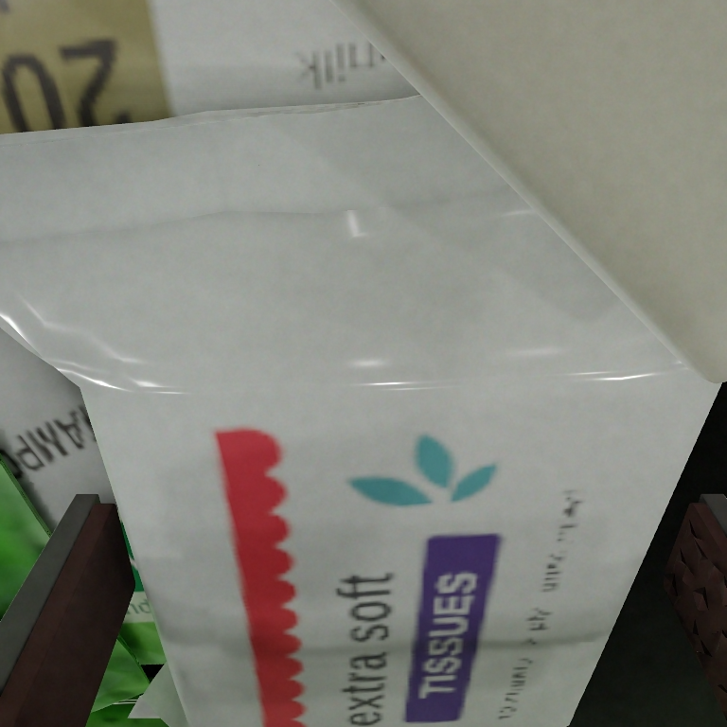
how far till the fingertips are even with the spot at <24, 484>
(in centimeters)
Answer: Approx. 1.2 cm.
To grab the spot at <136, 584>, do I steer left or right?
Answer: For the spot at <136, 584>, it's left.
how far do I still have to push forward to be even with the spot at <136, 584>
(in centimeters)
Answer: About 1.9 cm, forward only.
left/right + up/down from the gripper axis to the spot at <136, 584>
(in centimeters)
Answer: The gripper should go 5.4 cm to the left and 3.1 cm down.
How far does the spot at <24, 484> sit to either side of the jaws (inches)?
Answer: 2.6 in to the left, more or less.
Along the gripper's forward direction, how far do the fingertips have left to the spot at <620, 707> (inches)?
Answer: About 1.7 in.
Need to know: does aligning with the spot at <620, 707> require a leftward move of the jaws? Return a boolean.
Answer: False
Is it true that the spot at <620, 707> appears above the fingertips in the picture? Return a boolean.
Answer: False.
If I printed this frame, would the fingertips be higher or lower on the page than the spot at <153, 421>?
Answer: The fingertips are lower in the frame.
